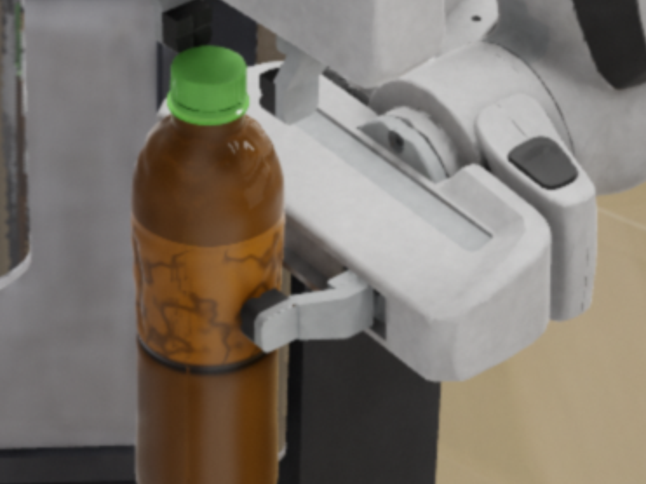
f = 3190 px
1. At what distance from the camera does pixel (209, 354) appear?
4.2 ft
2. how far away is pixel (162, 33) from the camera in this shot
4.1 ft
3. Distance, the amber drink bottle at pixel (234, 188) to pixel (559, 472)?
5.1 ft
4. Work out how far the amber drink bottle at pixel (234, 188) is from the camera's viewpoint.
4.1 ft
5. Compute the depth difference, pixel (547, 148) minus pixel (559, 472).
-4.7 ft
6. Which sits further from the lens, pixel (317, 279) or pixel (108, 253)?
pixel (108, 253)
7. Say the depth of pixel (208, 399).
4.3 ft
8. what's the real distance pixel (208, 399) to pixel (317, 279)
0.2 ft
